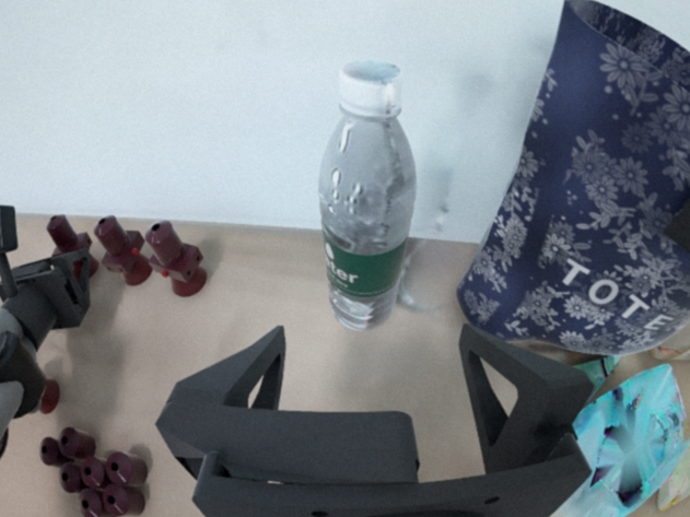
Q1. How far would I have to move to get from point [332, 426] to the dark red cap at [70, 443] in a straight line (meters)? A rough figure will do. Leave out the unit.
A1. 0.30

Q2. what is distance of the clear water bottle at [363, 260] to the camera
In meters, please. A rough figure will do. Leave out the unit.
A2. 0.22

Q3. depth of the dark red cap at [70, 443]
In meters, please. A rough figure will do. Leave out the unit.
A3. 0.21

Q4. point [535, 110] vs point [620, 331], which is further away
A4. point [620, 331]

